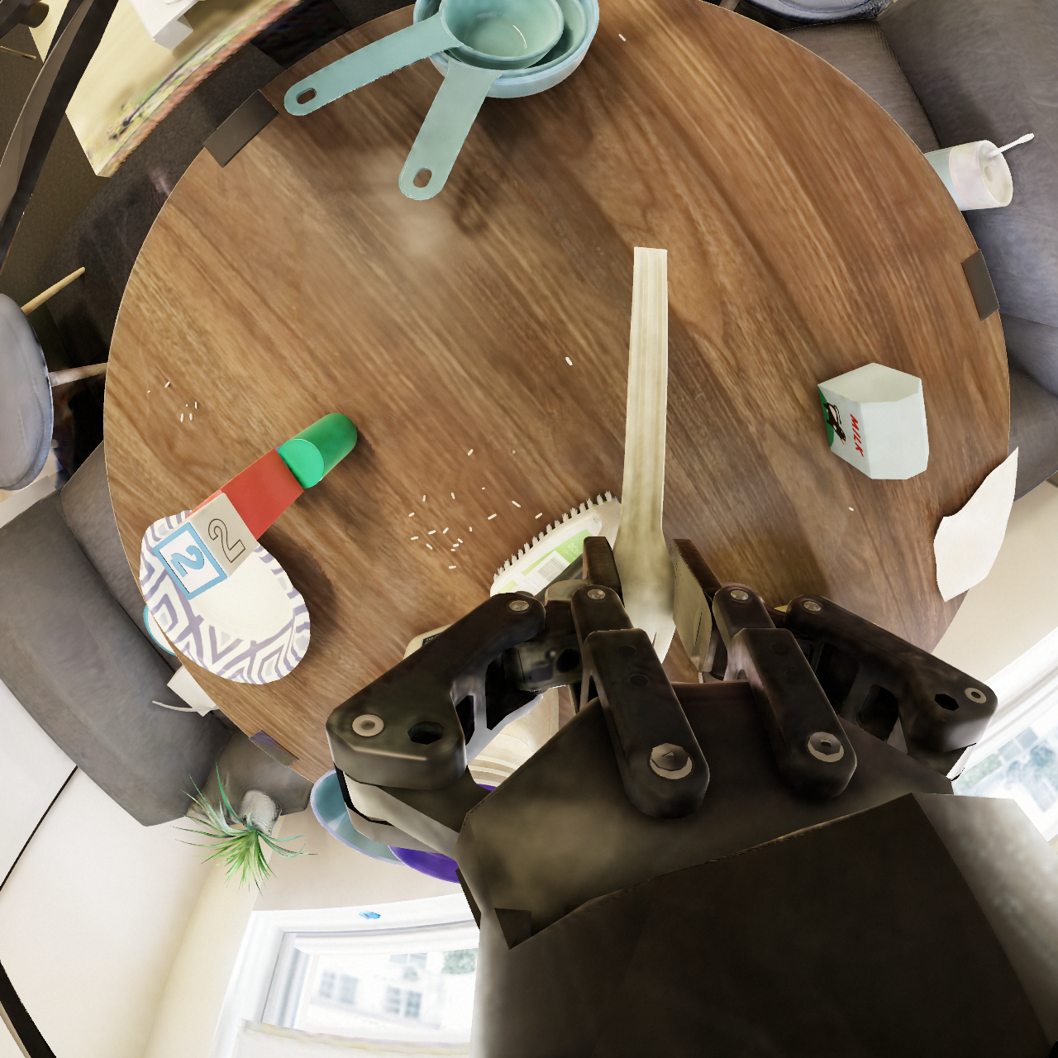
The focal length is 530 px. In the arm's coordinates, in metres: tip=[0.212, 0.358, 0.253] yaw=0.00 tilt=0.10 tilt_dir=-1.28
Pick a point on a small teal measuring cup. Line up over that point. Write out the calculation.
Small teal measuring cup: at (479, 27)
Spot straight below the gripper: (583, 429)
Gap right in the image ≈ -0.063 m
Gap up in the image ≈ 0.245 m
Image right, in the arm's axes = (cos(yaw), sin(yaw)) = (cos(0.00), sin(0.00)) = (1.000, 0.000)
Image up, in the arm's axes = (-sin(yaw), cos(yaw)) = (0.000, 1.000)
Move = gap right · image right + gap up · image up = -0.063 · (1.000, 0.000) + 0.245 · (0.000, 1.000) = (-0.063, 0.245) m
Target = tip + move = (0.212, 0.358) + (-0.063, 0.245) = (0.149, 0.603) m
Length of the move = √((-0.063)² + 0.245²) = 0.253 m
Already lined up (within 0.02 m)? 0.253 ≥ 0.02, so no
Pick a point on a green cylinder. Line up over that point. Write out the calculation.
Green cylinder: at (339, 435)
Spot straight below the gripper: (583, 429)
Gap right in the image ≈ -0.145 m
Gap up in the image ≈ 0.005 m
Image right, in the arm's axes = (cos(yaw), sin(yaw)) = (cos(0.00), sin(0.00)) = (1.000, 0.000)
Image up, in the arm's axes = (-sin(yaw), cos(yaw)) = (0.000, 1.000)
Move = gap right · image right + gap up · image up = -0.145 · (1.000, 0.000) + 0.005 · (0.000, 1.000) = (-0.145, 0.005) m
Target = tip + move = (0.212, 0.358) + (-0.145, 0.005) = (0.067, 0.363) m
Length of the move = √((-0.145)² + 0.005²) = 0.145 m
Already lined up (within 0.02 m)? 0.145 ≥ 0.02, so no
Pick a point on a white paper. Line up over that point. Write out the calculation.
White paper: at (970, 551)
Spot straight below the gripper: (583, 429)
Gap right in the image ≈ 0.363 m
Gap up in the image ≈ -0.084 m
Image right, in the arm's axes = (cos(yaw), sin(yaw)) = (cos(0.00), sin(0.00)) = (1.000, 0.000)
Image up, in the arm's axes = (-sin(yaw), cos(yaw)) = (0.000, 1.000)
Move = gap right · image right + gap up · image up = 0.363 · (1.000, 0.000) + (-0.084) · (0.000, 1.000) = (0.363, -0.084) m
Target = tip + move = (0.212, 0.358) + (0.363, -0.084) = (0.575, 0.274) m
Length of the move = √(0.363² + (-0.084)²) = 0.373 m
Already lined up (within 0.02 m)? 0.373 ≥ 0.02, so no
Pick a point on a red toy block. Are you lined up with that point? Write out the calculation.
Red toy block: at (273, 497)
Spot straight below the gripper: (583, 429)
Gap right in the image ≈ -0.162 m
Gap up in the image ≈ -0.009 m
Image right, in the arm's axes = (cos(yaw), sin(yaw)) = (cos(0.00), sin(0.00)) = (1.000, 0.000)
Image up, in the arm's axes = (-sin(yaw), cos(yaw)) = (0.000, 1.000)
Move = gap right · image right + gap up · image up = -0.162 · (1.000, 0.000) + (-0.009) · (0.000, 1.000) = (-0.162, -0.009) m
Target = tip + move = (0.212, 0.358) + (-0.162, -0.009) = (0.050, 0.349) m
Length of the move = √((-0.162)² + (-0.009)²) = 0.162 m
Lined up (within 0.02 m)? 0.162 ≥ 0.02, so no
